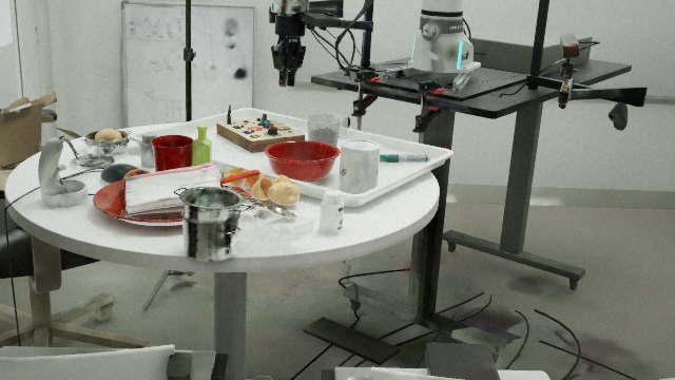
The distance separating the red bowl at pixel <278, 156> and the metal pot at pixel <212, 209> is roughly 1.7 ft.
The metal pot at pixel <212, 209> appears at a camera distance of 3.9 ft.
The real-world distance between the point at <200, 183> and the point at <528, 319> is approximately 5.3 ft.
